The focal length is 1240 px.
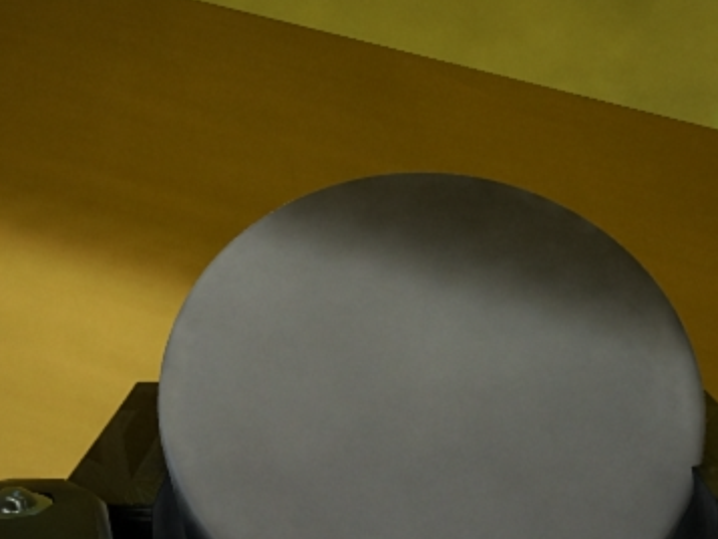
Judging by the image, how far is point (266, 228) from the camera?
106 millimetres

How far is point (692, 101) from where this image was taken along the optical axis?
206 mm

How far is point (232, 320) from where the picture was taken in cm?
10.1

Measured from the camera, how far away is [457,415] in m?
0.096

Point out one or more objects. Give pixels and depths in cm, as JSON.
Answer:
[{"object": "grey cylinder", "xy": [503, 461], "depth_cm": 9.3}]

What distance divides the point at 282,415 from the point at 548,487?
0.82 inches

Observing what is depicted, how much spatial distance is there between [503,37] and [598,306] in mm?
116

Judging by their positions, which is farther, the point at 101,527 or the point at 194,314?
the point at 194,314

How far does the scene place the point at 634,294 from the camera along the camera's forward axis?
0.336 ft

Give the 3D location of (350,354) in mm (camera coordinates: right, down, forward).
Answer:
(-1, 7, 99)

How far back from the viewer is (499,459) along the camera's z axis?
0.094 m

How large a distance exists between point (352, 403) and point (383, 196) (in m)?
0.021

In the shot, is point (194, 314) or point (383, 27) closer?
point (194, 314)

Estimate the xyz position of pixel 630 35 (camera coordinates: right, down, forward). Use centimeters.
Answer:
(4.4, -3.8, 20.0)

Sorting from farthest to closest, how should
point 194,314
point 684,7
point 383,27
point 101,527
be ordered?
1. point 383,27
2. point 684,7
3. point 194,314
4. point 101,527

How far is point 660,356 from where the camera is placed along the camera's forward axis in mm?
99

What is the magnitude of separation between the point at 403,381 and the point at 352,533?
0.044ft

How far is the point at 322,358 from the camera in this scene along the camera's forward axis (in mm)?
99
